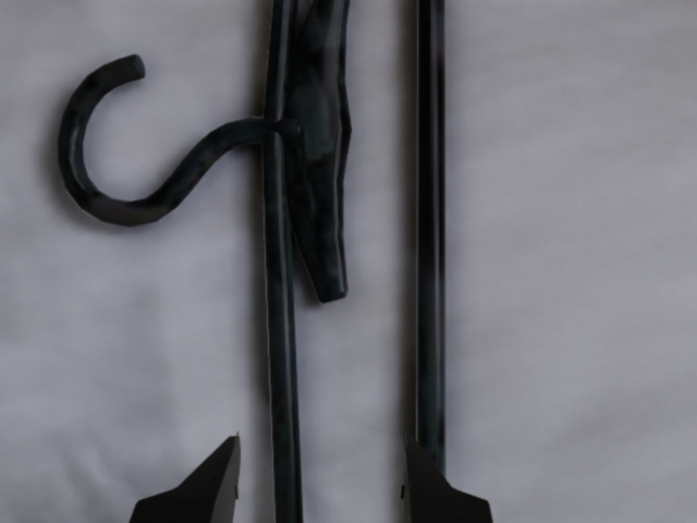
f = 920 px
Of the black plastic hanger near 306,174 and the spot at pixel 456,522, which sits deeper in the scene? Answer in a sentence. I think the black plastic hanger near 306,174.
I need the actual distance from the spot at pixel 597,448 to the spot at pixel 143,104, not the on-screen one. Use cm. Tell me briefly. Around 15.3 cm, point to point.
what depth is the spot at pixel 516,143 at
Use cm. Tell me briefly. About 23.7 cm.
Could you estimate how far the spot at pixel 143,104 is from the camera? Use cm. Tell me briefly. Roughly 26.0 cm from the viewpoint.
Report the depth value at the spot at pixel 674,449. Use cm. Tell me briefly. Somewhere near 22.0 cm.
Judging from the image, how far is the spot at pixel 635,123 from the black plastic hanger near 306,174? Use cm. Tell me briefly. Estimated: 8.4 cm.
